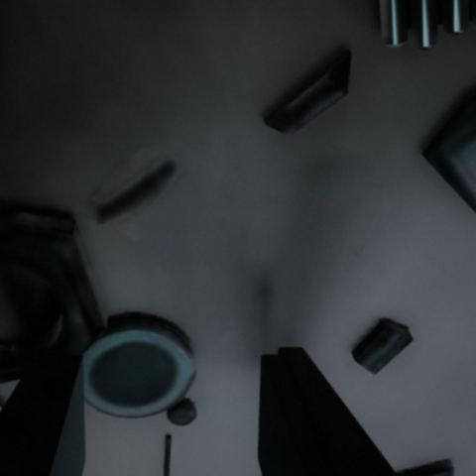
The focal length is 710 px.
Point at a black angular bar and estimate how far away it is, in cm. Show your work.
Pixel: (334, 83)
Endpoints: (276, 130), (349, 69)
Apparent span = √((349 − 276)² + (130 − 69)²) = 95 px
Actual span ≈ 1.4 cm
Depth = focal length × actual span ÷ apparent span = 710 × 1.4 ÷ 95 = 10.5 cm
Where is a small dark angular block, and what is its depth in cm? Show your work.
Pixel: (375, 352)
Endpoints: (362, 365), (400, 327)
Apparent span = √((400 − 362)² + (365 − 327)²) = 54 px
Actual span ≈ 1.0 cm
Depth = focal length × actual span ÷ apparent span = 710 × 1.0 ÷ 54 = 13.1 cm
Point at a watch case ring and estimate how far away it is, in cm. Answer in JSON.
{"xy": [17, 237], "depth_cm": 11.5}
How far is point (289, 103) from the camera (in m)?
0.109
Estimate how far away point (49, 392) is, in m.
0.103
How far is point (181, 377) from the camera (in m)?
0.135
